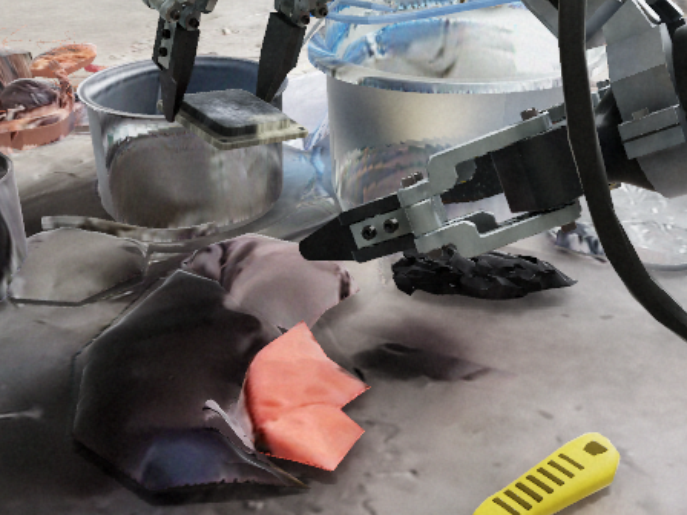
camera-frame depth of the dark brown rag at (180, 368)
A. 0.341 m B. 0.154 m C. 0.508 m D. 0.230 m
C. 0.508 m
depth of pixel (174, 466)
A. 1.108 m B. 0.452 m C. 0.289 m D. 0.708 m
B. 0.452 m
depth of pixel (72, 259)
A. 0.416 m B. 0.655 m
B. 0.655 m
